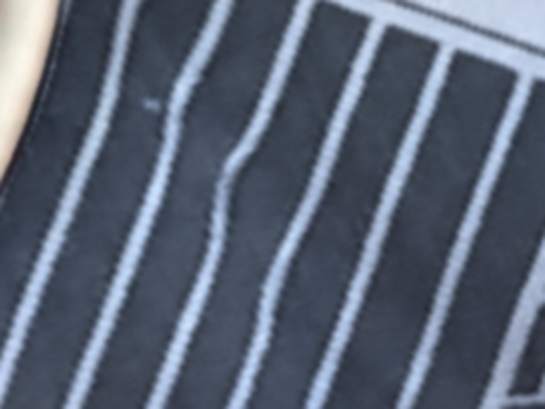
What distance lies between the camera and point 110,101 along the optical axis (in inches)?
10.00

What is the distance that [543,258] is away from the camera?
0.254 meters

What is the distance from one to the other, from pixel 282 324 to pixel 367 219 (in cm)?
1.9

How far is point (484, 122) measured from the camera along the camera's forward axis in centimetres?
25.5

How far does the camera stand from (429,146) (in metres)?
0.255

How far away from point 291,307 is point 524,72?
0.047m

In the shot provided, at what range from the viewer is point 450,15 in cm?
25.6

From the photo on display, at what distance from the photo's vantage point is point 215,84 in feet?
0.825

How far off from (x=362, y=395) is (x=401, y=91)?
1.71 inches

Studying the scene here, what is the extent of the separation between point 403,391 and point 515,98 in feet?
0.146

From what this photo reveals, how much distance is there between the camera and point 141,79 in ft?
0.831

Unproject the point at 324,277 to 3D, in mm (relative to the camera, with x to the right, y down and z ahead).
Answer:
(7, 10, 250)

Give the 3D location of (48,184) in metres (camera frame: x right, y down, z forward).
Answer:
(-0.032, -0.003, 0.254)

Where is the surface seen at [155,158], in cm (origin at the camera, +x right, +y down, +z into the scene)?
(-1.6, -0.7, 25.3)

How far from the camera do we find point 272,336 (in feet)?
0.821

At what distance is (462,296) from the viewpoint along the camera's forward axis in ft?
0.828
